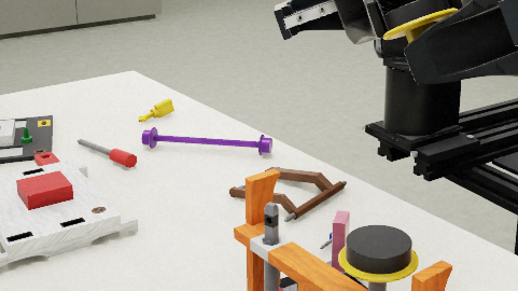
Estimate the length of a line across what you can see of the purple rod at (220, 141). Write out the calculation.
Actual size ~ 17.1 cm
Edges: (141, 137), (272, 145)
Size in the image = sqrt((272 - 141)**2 + (145 - 137)**2) = 131 px
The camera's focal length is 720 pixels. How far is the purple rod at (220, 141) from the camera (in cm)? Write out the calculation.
Distance from the camera = focal length * actual size / size in the image = 720 * 17.1 / 131 = 94.0 cm
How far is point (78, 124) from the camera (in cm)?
101.8
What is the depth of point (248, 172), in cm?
87.8
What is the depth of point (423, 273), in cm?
38.0
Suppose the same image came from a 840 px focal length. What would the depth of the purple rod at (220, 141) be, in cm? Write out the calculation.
Distance from the camera = focal length * actual size / size in the image = 840 * 17.1 / 131 = 109.6 cm
